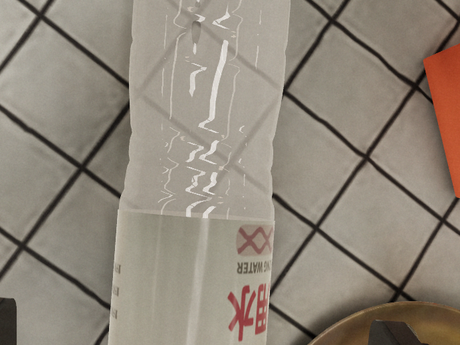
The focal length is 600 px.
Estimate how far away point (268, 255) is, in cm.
20.3
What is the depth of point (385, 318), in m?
0.25
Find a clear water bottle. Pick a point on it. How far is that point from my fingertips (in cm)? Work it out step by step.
Where the fingertips would meet: at (192, 335), depth ≈ 15.1 cm
Clear water bottle: at (208, 34), depth ≈ 18.7 cm
Forward = object depth - fingertip depth = 18.7 - 15.1 = 3.6 cm
Right of the fingertips ≈ 0.4 cm
Down from the fingertips ≈ -8.6 cm
Distance = √(forward² + right² + down²) = √(3.6² + 0.4² + (-8.6)²) = 9.3 cm
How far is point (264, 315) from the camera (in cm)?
20.3
